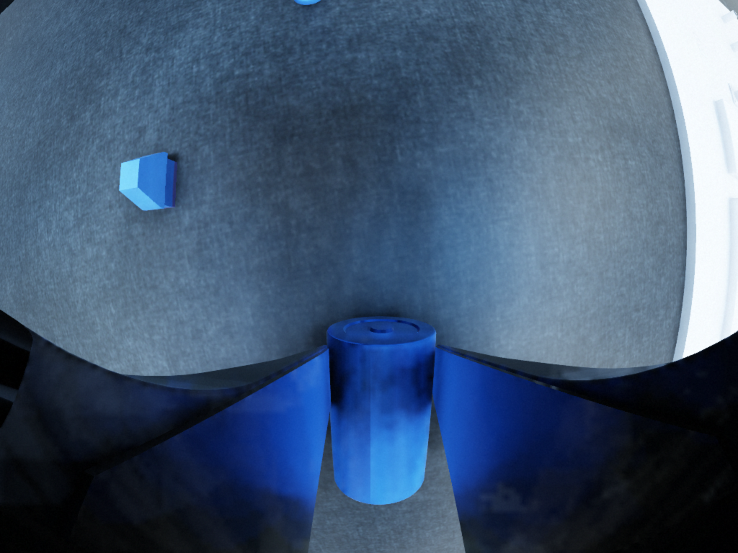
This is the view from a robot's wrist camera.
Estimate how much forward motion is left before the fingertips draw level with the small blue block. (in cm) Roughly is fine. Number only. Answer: 3
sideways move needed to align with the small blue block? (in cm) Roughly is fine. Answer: left: 8
